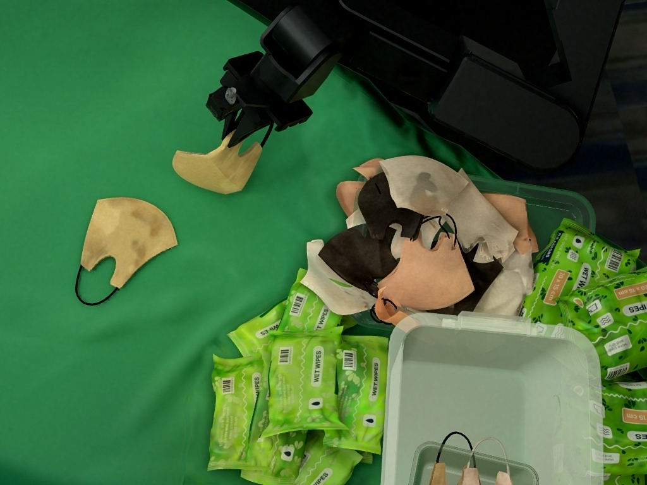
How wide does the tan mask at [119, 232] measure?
From the image, the width of the tan mask at [119, 232] is estimated at 13 centimeters.
